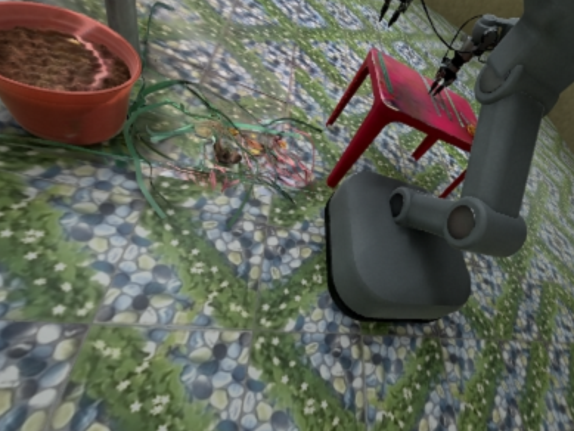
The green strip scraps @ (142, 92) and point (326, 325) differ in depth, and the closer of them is point (326, 325).
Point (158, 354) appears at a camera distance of 85.5 cm.
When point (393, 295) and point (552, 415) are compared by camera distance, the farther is point (552, 415).
